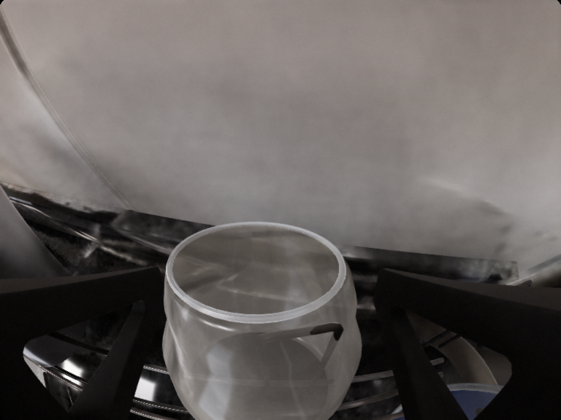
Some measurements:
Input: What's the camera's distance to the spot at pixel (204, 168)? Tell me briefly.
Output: The spot at pixel (204, 168) is at a depth of 3.7 in.
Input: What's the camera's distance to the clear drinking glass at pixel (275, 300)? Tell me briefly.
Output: The clear drinking glass at pixel (275, 300) is at a depth of 2.2 in.
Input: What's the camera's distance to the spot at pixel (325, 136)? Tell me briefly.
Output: The spot at pixel (325, 136) is at a depth of 2.8 in.
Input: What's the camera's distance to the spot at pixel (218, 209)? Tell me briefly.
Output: The spot at pixel (218, 209) is at a depth of 5.0 in.
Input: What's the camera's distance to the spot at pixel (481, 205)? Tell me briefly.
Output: The spot at pixel (481, 205) is at a depth of 3.3 in.
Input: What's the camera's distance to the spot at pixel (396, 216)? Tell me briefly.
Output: The spot at pixel (396, 216) is at a depth of 4.2 in.
